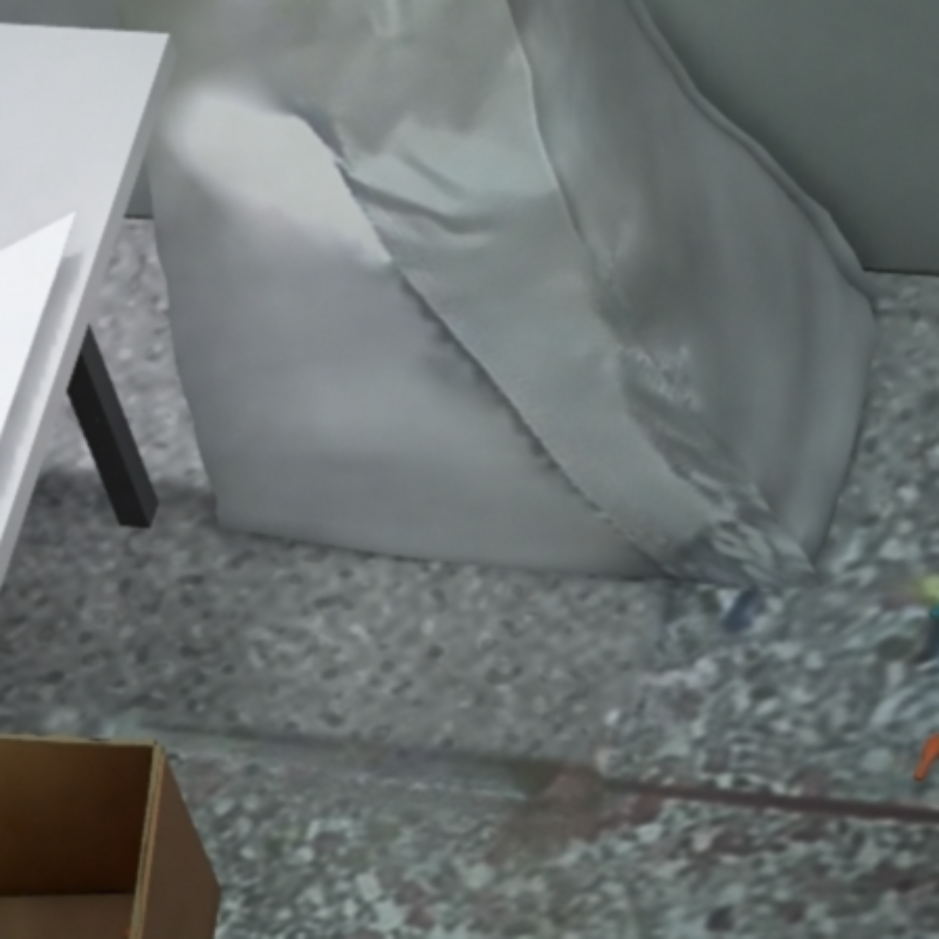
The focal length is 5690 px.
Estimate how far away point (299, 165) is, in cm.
481.9
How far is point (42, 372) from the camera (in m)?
4.524
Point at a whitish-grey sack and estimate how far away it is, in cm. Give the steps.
Pixel: (393, 21)
Edges: (154, 231), (709, 102)
Apparent span = √((709 - 154)² + (231 - 102)²) = 570 px
Physical span ≈ 50.4 cm
Distance = focal length · physical span / apparent span = 5690 · 50.4 / 570 = 503.1 cm
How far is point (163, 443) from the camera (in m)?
5.295
